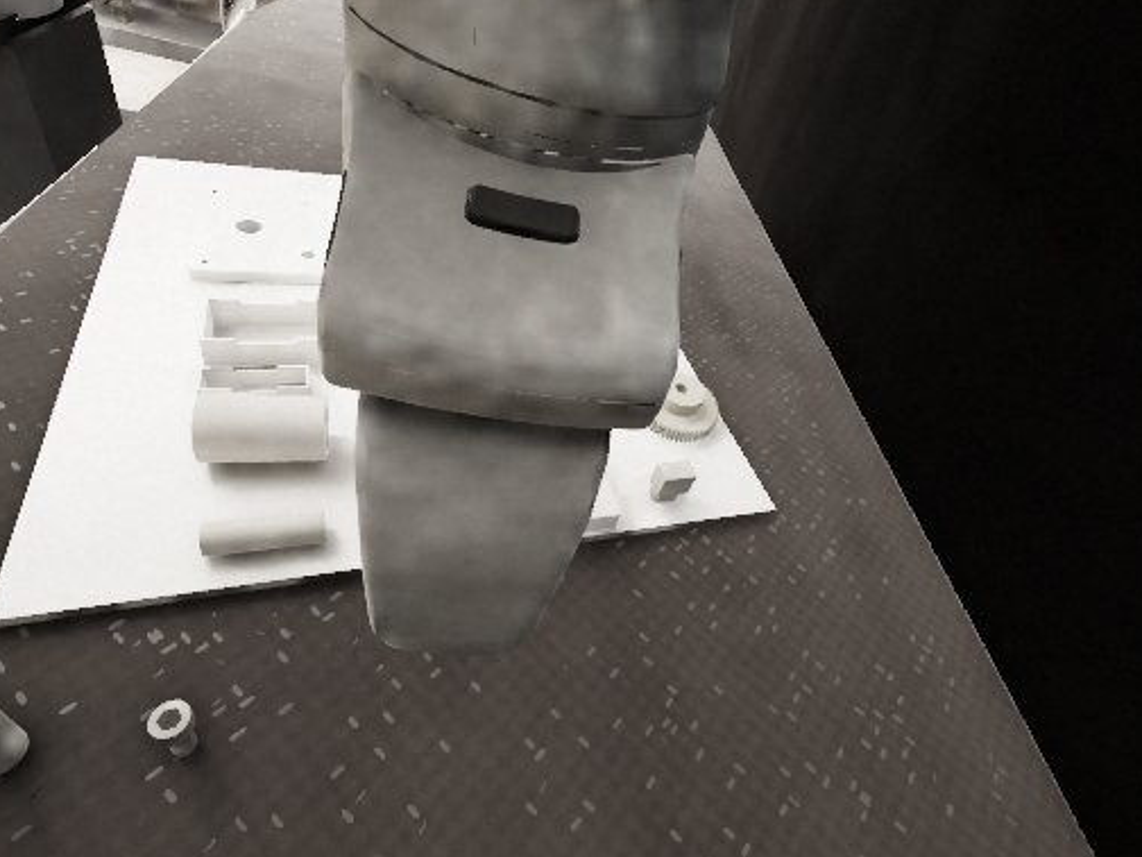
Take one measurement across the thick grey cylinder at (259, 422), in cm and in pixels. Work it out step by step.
True size: about 3.2 cm
Edge pixels: (259, 397), (259, 461)
Size in the image = 461 - 397 = 64 px
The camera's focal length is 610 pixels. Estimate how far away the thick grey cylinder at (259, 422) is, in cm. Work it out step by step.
Distance = focal length * true size / size in the image = 610 * 3.2 / 64 = 30.5 cm
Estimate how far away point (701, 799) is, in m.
0.27
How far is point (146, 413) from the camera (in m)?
0.32
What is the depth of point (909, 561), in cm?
39.4
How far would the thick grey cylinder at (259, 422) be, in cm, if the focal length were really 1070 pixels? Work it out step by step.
Distance = focal length * true size / size in the image = 1070 * 3.2 / 64 = 53.5 cm
